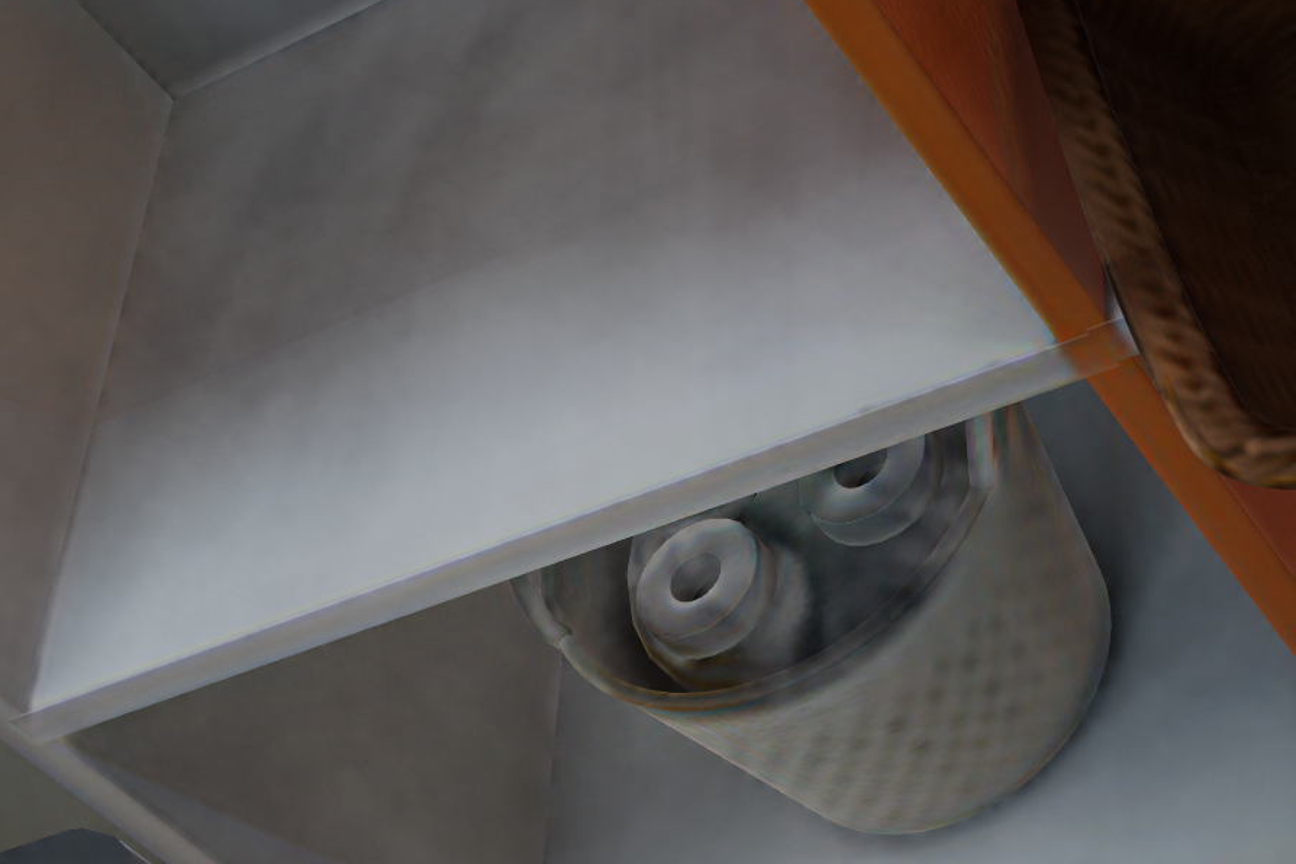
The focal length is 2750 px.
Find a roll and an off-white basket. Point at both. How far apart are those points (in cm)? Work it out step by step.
Roll: at (676, 582), depth ≈ 103.8 cm
Off-white basket: at (860, 735), depth ≈ 99.7 cm
Difference in the image plane ≈ 8.4 cm
Depth difference = 103.8 - 99.7 = 4.1 cm
Straight-line distance = sqrt(difference in the image plane^2 + depth difference^2) = sqrt(8.4^2 + 4.1^2) = 9.3 cm
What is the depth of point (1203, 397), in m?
0.624
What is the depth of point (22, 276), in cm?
100.4
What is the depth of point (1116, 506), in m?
1.114
